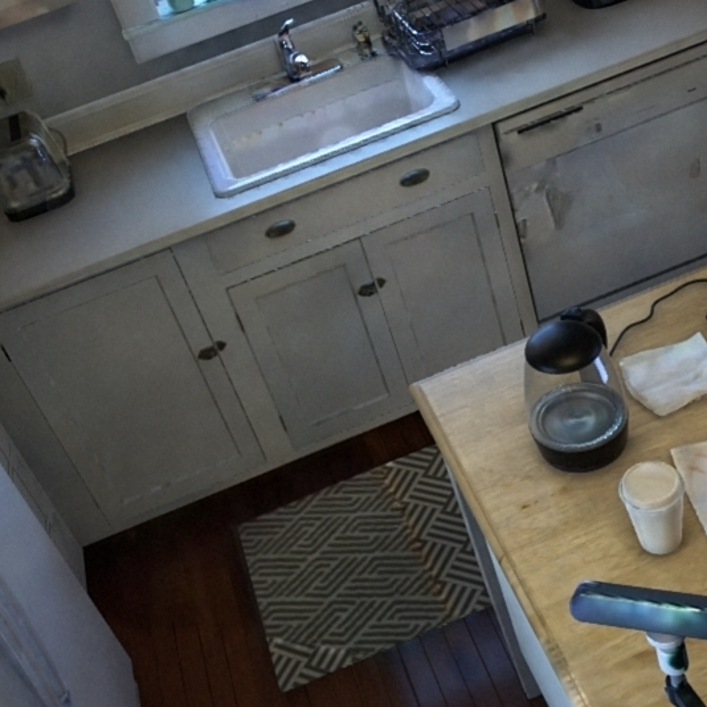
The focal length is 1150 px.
When the white paper towel at pixel [701, 370] and the point at [576, 217] are compared by camera distance, the farther is the point at [576, 217].
When the dish rack at pixel [462, 21] and the white cup at pixel [667, 528] are compared by camera distance, the farther is the dish rack.
When the point at [415, 483] and the point at [637, 433] are compared by camera distance, the farther is the point at [415, 483].
